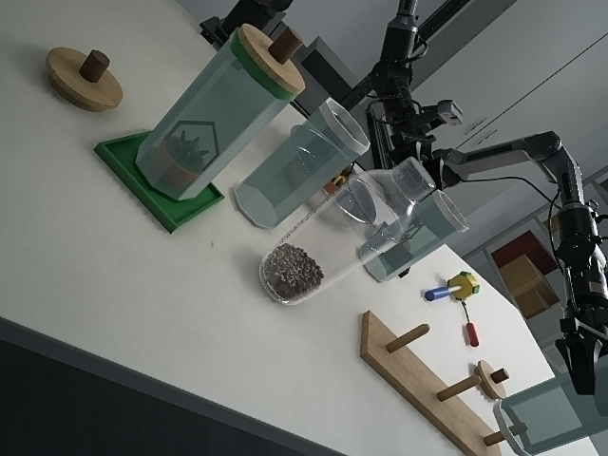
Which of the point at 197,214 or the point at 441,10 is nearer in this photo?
the point at 197,214

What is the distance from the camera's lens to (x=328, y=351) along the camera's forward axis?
0.54 metres

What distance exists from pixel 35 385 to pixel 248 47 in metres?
0.96

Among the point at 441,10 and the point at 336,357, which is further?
the point at 441,10

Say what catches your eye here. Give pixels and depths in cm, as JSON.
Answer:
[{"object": "tall translucent container", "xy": [218, 134], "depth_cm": 42.8}, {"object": "wooden rack", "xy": [413, 389], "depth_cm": 61.3}, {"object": "jar", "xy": [261, 201], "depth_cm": 56.7}, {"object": "clear shaker bottle", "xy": [322, 231], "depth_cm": 46.4}, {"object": "green tray", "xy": [116, 151], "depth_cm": 46.1}]

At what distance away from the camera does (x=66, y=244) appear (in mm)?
355

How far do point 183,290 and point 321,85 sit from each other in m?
1.20

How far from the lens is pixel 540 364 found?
4.391 feet

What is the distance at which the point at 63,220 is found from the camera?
1.202 feet

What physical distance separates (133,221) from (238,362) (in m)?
0.17

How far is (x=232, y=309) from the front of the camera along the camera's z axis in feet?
1.50

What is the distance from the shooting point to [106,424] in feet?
3.42

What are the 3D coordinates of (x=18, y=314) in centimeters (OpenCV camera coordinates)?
(-19.4, 5.9, 29.5)

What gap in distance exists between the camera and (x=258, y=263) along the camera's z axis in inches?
21.35

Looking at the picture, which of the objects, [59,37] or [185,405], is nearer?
[185,405]

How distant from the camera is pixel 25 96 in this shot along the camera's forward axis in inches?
16.52

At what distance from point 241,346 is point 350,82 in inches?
50.23

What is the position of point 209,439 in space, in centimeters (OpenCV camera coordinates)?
(-26.7, 59.6, 122.0)
